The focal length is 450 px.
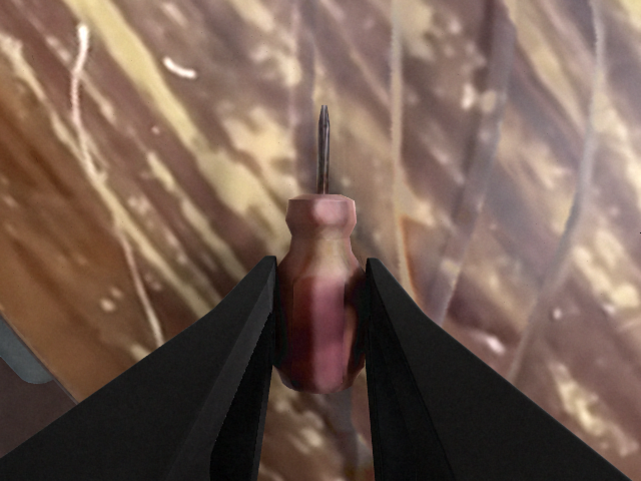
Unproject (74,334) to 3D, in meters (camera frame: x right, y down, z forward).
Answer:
(-0.076, 0.029, 0.139)

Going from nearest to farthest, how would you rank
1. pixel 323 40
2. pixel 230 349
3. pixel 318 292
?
pixel 230 349
pixel 318 292
pixel 323 40

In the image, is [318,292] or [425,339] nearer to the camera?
[425,339]

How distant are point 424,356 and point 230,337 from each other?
0.03m

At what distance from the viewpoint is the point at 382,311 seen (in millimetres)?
86

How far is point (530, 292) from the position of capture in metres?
0.14

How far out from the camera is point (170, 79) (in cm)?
12.9

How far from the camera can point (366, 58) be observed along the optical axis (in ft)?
0.42

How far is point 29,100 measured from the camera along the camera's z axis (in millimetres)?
130

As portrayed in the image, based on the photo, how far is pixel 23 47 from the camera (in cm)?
12.8

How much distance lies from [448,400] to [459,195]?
8.5cm

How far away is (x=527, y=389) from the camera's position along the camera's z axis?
139 millimetres

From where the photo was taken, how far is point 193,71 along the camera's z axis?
0.422 ft

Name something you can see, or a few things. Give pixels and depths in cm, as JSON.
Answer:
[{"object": "stubby red screwdriver", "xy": [322, 258], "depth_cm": 10.6}]

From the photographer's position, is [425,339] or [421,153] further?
[421,153]

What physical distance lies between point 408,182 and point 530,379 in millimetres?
72

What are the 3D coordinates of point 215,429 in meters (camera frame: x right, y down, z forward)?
(-0.015, 0.027, 0.063)

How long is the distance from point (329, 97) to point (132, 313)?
0.288 feet
